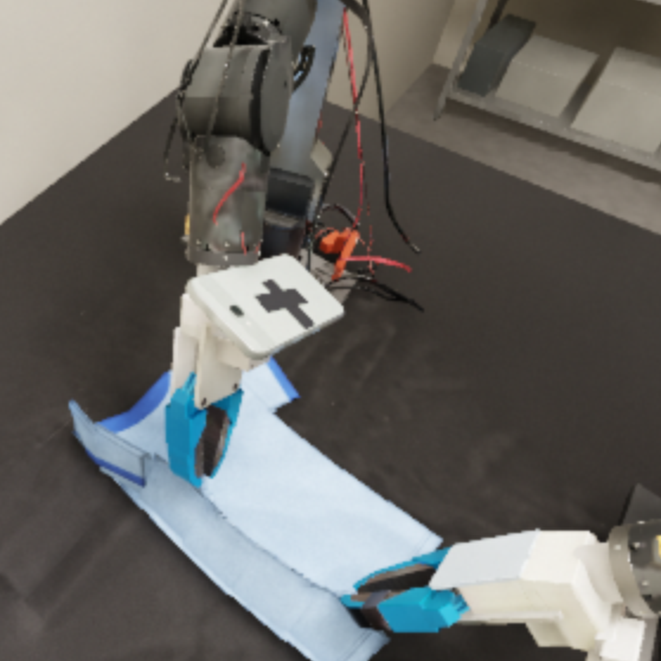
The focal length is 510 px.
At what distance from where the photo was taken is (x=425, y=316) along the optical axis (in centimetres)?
88.3

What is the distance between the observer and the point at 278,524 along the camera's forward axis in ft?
1.888

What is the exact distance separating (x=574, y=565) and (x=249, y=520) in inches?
13.24

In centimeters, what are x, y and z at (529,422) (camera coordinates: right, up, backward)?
(25.1, -14.5, -78.1)

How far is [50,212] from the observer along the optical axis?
2.871 ft

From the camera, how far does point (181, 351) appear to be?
0.434 m

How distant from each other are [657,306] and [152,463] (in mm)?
830

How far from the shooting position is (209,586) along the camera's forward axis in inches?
19.87

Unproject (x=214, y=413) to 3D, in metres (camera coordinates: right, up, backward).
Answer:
(-0.114, -0.083, -0.487)

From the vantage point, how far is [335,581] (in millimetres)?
544

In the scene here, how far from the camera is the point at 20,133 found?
828 mm

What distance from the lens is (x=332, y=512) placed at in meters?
0.605

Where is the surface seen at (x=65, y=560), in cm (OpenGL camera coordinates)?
(-29.6, -25.4, -47.8)

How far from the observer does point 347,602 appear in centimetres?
42.4
